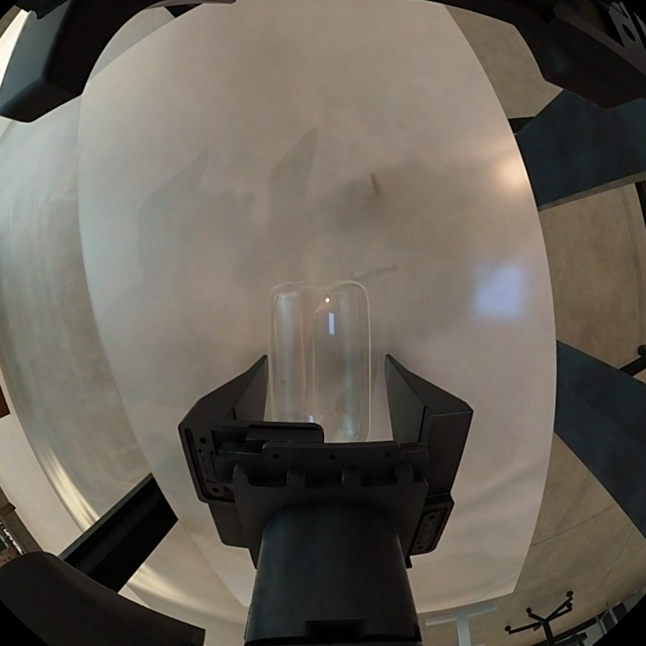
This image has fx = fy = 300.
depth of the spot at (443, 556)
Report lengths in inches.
9.2 inches.
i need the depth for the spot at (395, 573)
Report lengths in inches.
2.8 inches.
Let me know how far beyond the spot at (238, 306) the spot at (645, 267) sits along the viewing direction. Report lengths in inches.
18.8 inches.
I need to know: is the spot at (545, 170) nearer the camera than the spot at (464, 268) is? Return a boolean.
False
